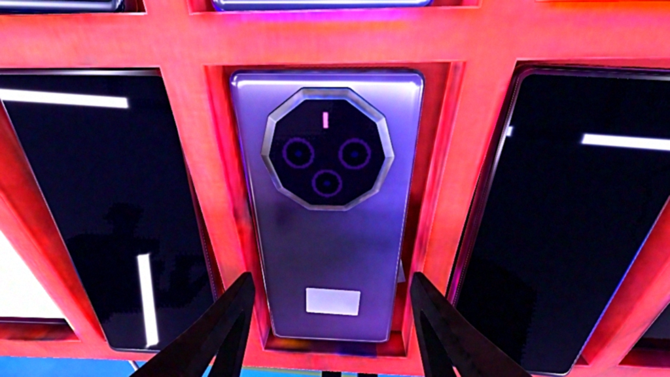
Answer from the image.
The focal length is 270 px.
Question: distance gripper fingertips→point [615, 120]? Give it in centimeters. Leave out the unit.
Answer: 12.9

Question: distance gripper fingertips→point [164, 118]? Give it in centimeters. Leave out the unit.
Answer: 9.9

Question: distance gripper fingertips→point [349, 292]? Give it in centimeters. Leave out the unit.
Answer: 4.1

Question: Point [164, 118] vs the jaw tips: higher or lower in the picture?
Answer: higher

